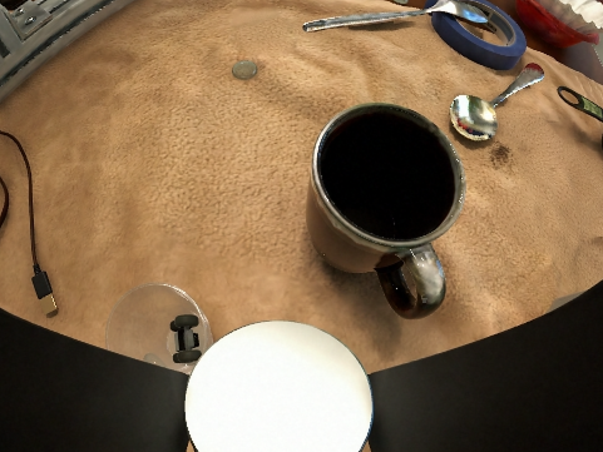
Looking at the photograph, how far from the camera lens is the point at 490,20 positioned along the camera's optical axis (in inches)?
13.06

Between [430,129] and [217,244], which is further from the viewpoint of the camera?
[217,244]

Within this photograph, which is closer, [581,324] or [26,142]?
[581,324]

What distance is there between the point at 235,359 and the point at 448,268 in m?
0.183

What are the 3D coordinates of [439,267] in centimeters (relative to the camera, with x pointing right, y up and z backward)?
(6.0, -1.7, -14.7)

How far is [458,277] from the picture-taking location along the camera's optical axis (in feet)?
0.728

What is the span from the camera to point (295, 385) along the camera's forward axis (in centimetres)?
7.2

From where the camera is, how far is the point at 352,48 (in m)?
0.294

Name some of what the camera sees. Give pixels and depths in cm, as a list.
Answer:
- red bowl (523, 1): 33.4 cm
- white coffee filters (576, 9): 33.9 cm
- usb cable (44, 288): 20.2 cm
- dark brown mug (381, 179): 22.3 cm
- jar lid (312, 390): 7.2 cm

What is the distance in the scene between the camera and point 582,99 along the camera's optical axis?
0.265 meters

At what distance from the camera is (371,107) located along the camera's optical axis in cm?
16.6

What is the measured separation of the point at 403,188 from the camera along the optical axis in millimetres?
215

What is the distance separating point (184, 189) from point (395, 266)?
5.82 inches

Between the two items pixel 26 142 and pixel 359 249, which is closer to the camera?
pixel 359 249

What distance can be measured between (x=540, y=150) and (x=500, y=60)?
0.098 metres

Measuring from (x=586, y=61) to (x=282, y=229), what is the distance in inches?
19.46

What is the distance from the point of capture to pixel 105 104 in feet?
0.857

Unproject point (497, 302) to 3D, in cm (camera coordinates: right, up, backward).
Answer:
(14.1, -5.3, -22.7)
